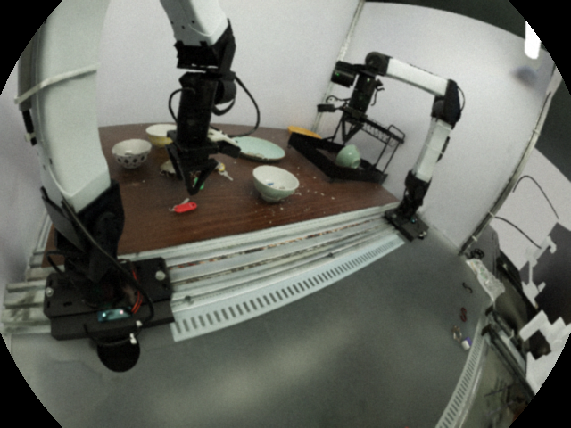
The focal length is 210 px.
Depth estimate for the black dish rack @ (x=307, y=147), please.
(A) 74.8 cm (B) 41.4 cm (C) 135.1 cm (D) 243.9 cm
(A) 74.8 cm
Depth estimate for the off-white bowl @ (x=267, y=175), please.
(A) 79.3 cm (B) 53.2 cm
(B) 53.2 cm
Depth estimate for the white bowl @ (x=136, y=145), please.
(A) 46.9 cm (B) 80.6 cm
(A) 46.9 cm
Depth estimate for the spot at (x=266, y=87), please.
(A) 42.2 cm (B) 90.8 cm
(B) 90.8 cm
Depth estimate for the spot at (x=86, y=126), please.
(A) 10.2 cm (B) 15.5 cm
(A) 10.2 cm
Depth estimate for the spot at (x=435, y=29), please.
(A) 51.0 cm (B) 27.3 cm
(A) 51.0 cm
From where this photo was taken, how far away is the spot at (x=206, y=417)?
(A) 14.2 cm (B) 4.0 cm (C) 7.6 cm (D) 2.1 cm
(A) 14.2 cm
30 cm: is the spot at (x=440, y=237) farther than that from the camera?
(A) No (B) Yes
(B) Yes
